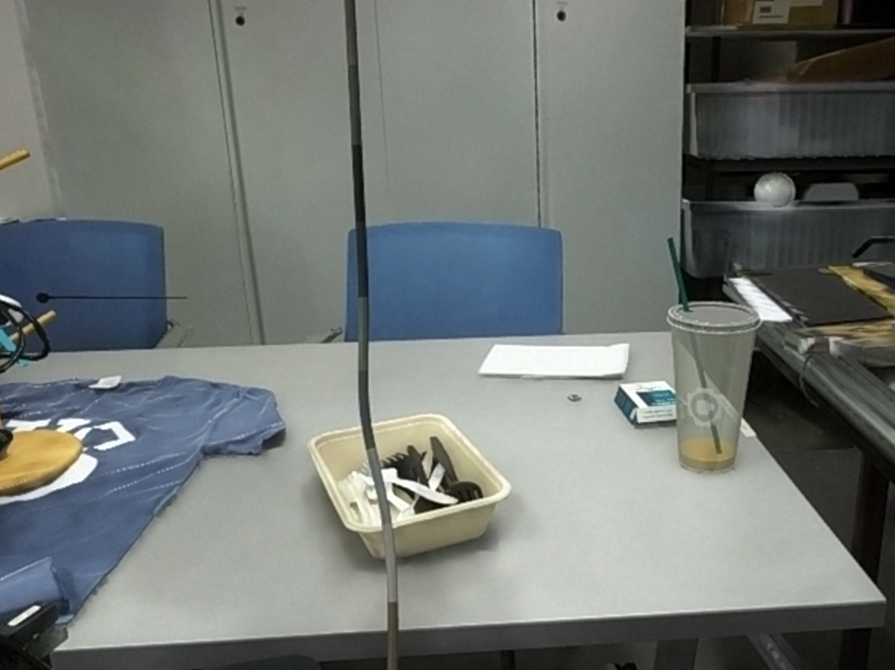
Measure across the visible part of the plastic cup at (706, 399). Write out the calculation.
Actual span: about 7.1 cm
Endpoints: (676, 398), (743, 401)
Apparent span = sqrt((743 - 676)^2 + (401 - 398)^2) = 67 px
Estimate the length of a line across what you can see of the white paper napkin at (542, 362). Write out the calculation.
Actual span: about 21.5 cm
Endpoints: (484, 362), (627, 362)
Apparent span = 627 - 484 = 143 px
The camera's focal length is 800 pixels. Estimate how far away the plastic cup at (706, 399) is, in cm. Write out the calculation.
Depth = focal length * actual span / apparent span = 800 * 7.1 / 67 = 84.8 cm
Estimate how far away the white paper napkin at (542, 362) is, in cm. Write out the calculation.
Depth = focal length * actual span / apparent span = 800 * 21.5 / 143 = 120.3 cm
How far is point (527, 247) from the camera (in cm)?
157.1
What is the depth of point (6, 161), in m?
0.837
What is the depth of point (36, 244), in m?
1.698
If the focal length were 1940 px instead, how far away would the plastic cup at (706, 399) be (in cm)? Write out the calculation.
Depth = focal length * actual span / apparent span = 1940 * 7.1 / 67 = 205.6 cm
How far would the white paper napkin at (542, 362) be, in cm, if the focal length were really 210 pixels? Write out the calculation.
Depth = focal length * actual span / apparent span = 210 * 21.5 / 143 = 31.6 cm
